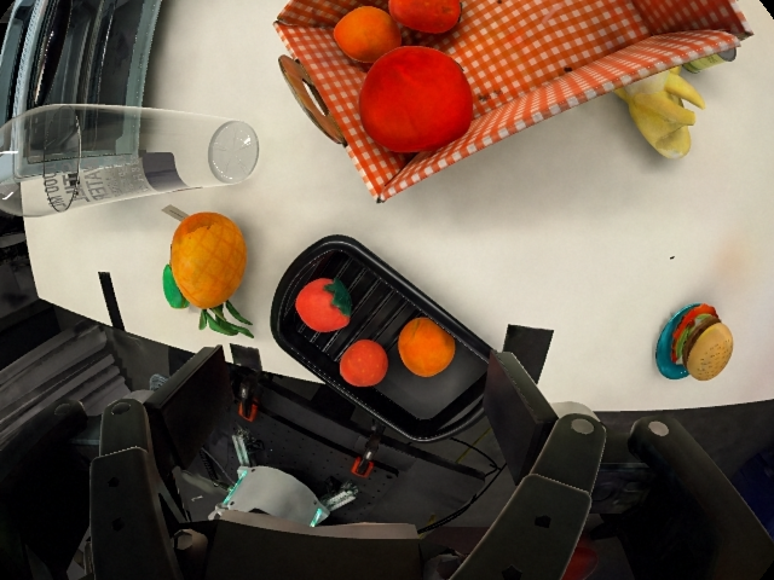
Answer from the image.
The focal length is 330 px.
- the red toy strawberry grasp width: 5.3 cm
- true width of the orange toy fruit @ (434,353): 5.6 cm
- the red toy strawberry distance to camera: 29.3 cm
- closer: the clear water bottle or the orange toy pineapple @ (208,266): The clear water bottle
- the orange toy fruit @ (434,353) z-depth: 29.1 cm
